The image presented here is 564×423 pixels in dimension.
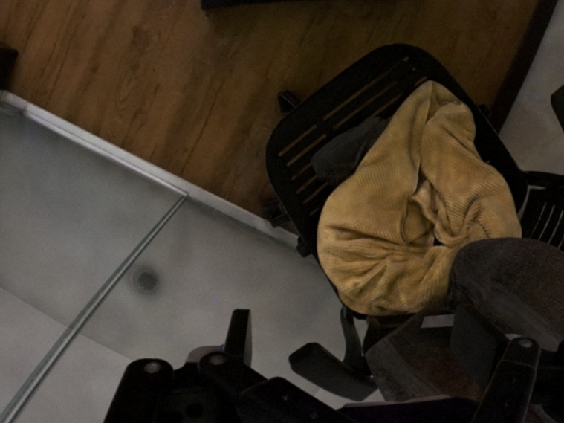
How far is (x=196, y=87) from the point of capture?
44.95 inches

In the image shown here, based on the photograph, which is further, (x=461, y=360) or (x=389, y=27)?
(x=389, y=27)

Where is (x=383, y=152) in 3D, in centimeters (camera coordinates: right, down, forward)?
(18.0, -10.5, 68.7)

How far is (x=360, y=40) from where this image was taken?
3.657 feet

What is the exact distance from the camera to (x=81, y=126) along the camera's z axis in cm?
115.8

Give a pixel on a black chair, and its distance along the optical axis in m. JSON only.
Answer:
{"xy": [348, 379], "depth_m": 0.536}

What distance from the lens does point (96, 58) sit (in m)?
1.102

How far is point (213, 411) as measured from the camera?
105 millimetres

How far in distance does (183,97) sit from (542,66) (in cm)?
110.4

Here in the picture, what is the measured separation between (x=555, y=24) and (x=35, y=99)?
1.720 meters

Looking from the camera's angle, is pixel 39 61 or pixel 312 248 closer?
pixel 312 248

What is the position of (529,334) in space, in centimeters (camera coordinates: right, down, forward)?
(33.6, 16.6, 44.7)

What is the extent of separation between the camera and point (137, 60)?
1.111m

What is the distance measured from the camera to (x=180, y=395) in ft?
0.329

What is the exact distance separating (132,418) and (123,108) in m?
1.224

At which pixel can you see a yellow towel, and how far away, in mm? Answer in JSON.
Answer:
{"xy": [426, 145], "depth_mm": 663}

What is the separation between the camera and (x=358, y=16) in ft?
3.590

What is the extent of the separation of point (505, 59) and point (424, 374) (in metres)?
1.109

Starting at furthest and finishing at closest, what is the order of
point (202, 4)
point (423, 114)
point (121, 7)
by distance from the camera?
point (121, 7)
point (202, 4)
point (423, 114)
